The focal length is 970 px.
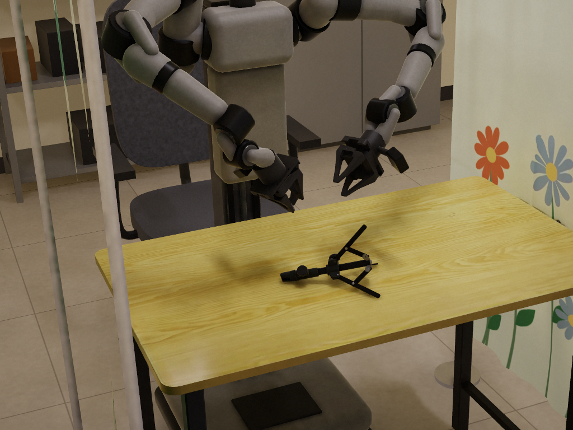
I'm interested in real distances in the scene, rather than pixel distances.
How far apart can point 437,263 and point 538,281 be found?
21.3cm

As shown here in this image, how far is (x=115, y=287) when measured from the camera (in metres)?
1.456

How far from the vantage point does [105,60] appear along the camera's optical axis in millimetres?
3019

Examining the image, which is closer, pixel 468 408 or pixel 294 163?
pixel 294 163

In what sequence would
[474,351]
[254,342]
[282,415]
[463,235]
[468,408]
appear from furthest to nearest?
1. [474,351]
2. [468,408]
3. [282,415]
4. [463,235]
5. [254,342]

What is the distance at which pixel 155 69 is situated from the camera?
1842mm

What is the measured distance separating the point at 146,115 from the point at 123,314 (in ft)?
5.563

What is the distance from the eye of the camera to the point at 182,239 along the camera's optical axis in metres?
2.220

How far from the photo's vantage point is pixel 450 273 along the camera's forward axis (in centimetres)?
202.1

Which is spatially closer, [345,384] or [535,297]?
[535,297]

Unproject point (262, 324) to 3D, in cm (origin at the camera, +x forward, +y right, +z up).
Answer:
(185.8, -4.7, -21.0)

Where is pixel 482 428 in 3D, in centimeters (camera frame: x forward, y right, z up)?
(274.2, 55.4, -60.4)

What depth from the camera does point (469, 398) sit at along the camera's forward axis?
2.690 metres

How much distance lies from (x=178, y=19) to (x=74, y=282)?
1782 mm

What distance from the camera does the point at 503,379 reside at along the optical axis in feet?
9.718

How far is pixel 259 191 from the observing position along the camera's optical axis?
1947mm

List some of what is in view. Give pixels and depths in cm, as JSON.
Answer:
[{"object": "black tabletop tripod", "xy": [293, 276], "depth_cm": 199.6}]

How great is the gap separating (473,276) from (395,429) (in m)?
0.893
